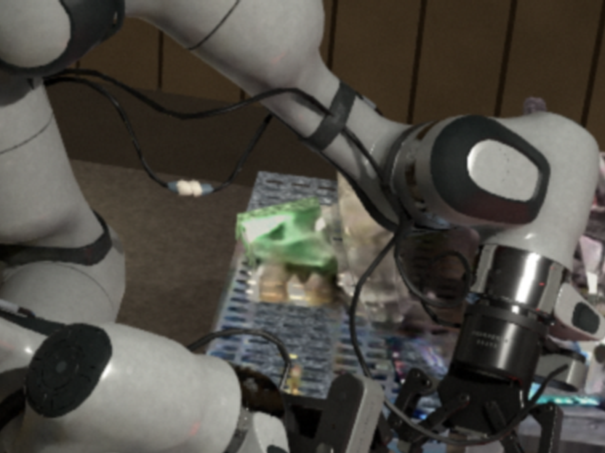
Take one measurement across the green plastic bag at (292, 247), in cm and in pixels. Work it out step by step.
Physical size: about 10.6 cm
Endpoints: (249, 257), (329, 239)
Size in pixels = sqrt((329 - 249)^2 + (257 - 239)^2) = 82 px
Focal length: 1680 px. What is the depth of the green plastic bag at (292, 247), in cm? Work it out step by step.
Distance from the camera = focal length * physical size / size in pixels = 1680 * 10.6 / 82 = 217.2 cm
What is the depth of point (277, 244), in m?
2.125
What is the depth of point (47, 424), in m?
1.127
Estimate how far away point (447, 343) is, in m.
2.033
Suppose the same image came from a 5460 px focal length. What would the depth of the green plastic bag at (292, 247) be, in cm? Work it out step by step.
Distance from the camera = focal length * physical size / size in pixels = 5460 * 10.6 / 82 = 705.8 cm
